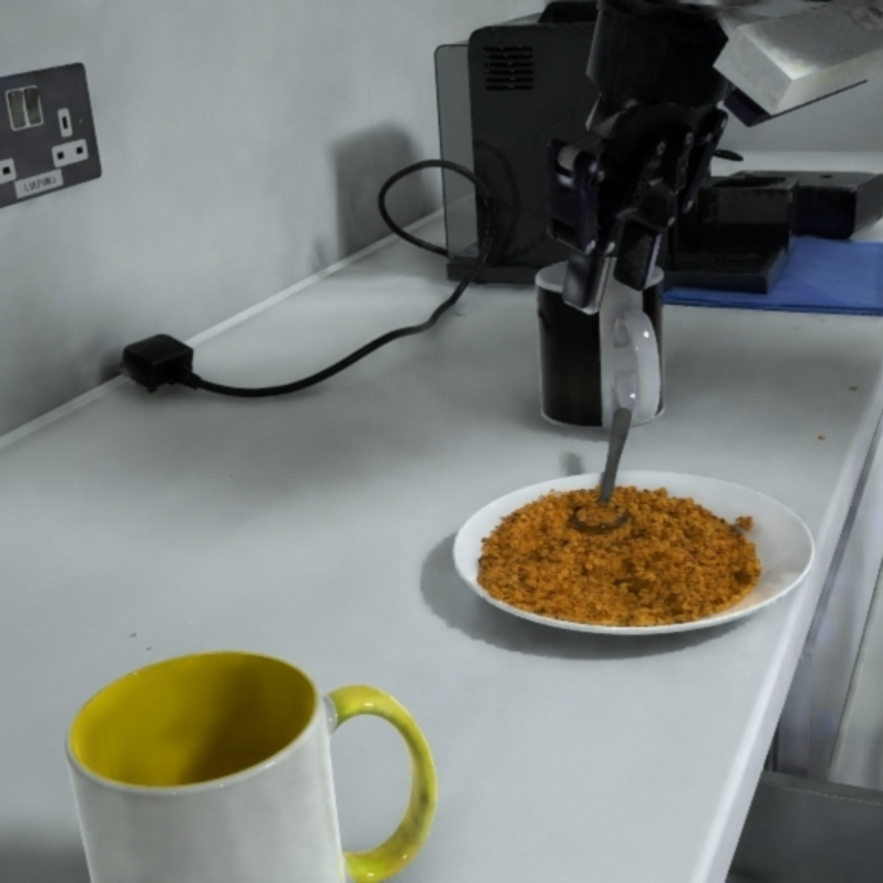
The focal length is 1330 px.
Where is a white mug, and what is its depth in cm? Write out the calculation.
Pixel: (253, 748)
Edges: (67, 767), (433, 767)
Apparent size = 433 - 67 = 366 px
Physical size ≈ 12.5 cm
Distance from the camera = focal length × physical size / apparent size = 1330 × 12.5 / 366 = 45.4 cm
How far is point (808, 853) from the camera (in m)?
0.752
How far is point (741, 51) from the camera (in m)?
0.581
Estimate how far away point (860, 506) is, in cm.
95.1
